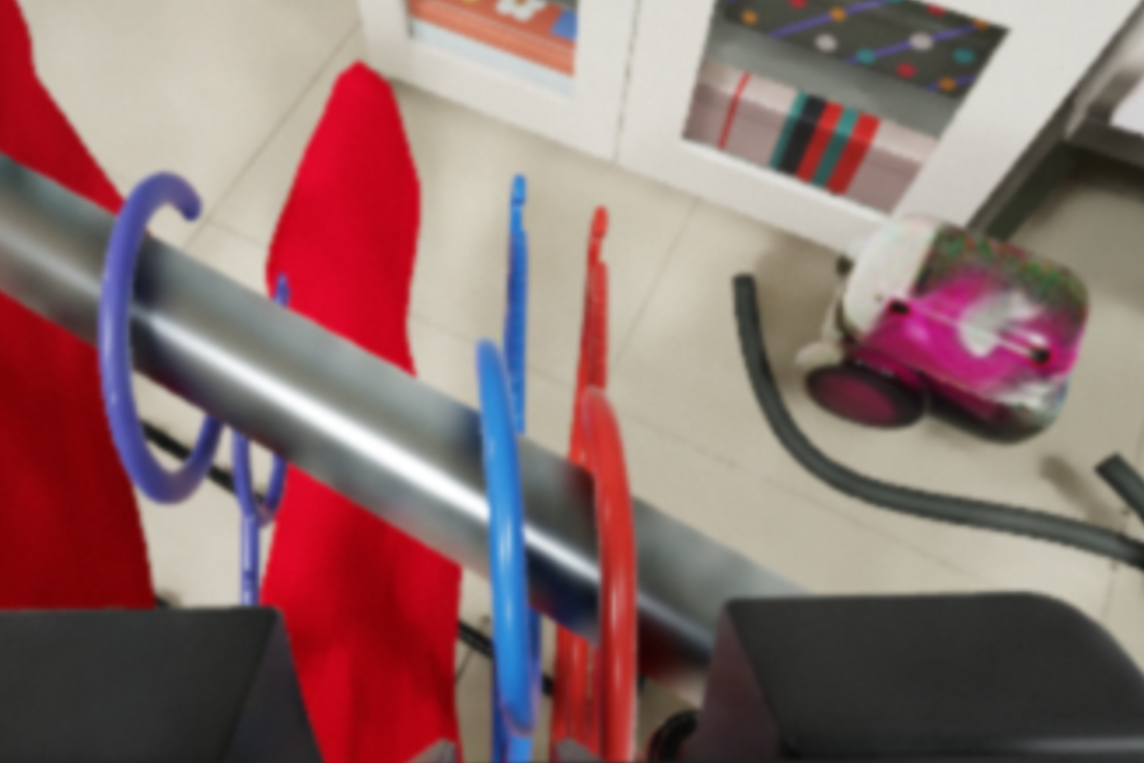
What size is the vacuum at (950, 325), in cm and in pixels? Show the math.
Actual size ≈ 22.0 cm
Edge pixels: (914, 423), (984, 234)
Size in the image = sqrt((984 - 914)^2 + (423 - 234)^2) = 202 px
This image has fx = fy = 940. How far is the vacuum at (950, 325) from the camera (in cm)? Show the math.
Distance = focal length * actual size / size in the image = 940 * 22.0 / 202 = 102.4 cm
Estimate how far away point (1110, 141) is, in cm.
87.5
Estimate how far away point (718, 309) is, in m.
1.218
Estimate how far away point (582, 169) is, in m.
1.329
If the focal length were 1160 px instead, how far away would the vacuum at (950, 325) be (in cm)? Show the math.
Distance = focal length * actual size / size in the image = 1160 * 22.0 / 202 = 126.3 cm
